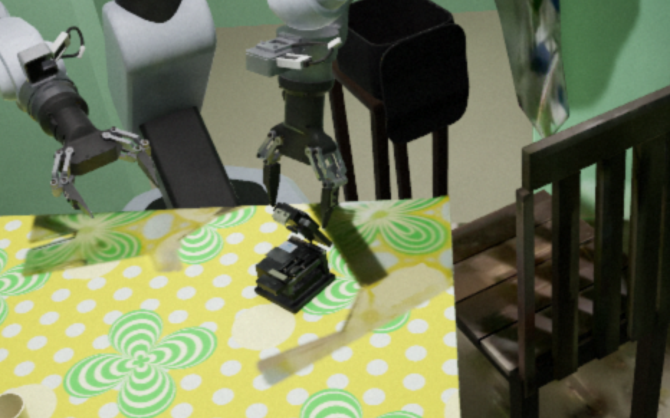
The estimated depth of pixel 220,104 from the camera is 3.03 m.
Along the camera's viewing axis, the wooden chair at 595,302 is 1.54 m out.
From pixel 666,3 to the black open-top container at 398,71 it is 0.73 m.
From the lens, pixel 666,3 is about 1.97 m away.
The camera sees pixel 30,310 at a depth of 1.31 m.
